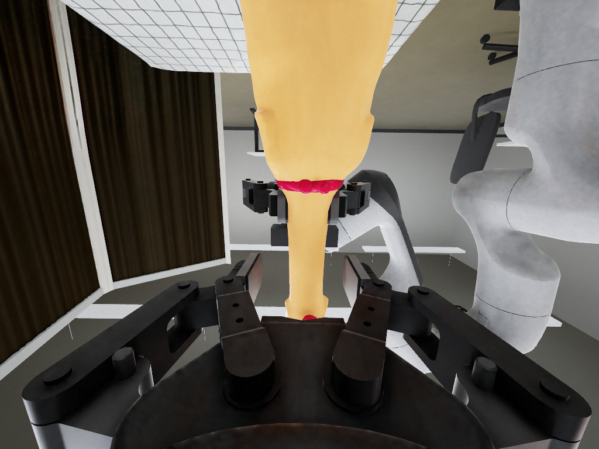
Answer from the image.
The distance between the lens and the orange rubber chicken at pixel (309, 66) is 10.7cm.
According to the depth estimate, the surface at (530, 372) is 6.1cm from the camera.
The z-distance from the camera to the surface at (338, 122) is 11.4cm.
